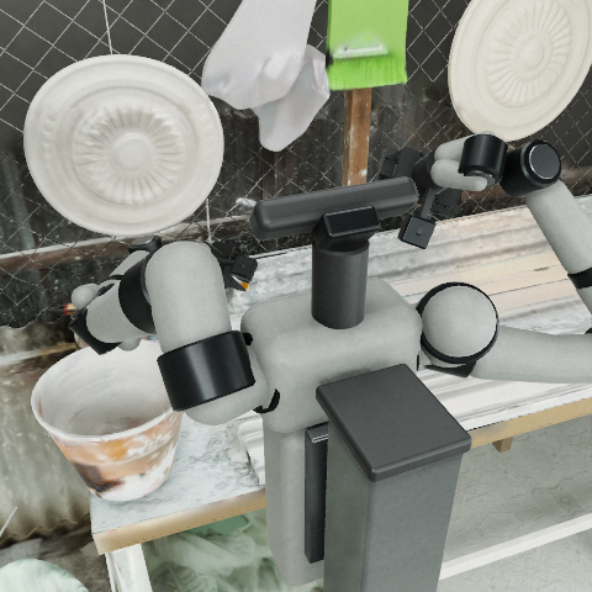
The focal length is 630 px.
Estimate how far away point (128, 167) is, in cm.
133.2
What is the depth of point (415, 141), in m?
1.871
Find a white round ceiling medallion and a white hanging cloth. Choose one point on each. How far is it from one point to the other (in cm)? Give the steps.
White round ceiling medallion: at (142, 120), depth ≈ 129.7 cm
White hanging cloth: at (265, 70), depth ≈ 132.5 cm
Offset in the image plane ≈ 27.7 cm
Depth offset = 132.5 - 129.7 = 2.8 cm
Straight-line distance = √(offset in the image plane² + depth offset²) = √(27.7² + 2.8²) = 27.8 cm
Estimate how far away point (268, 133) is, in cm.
146.5
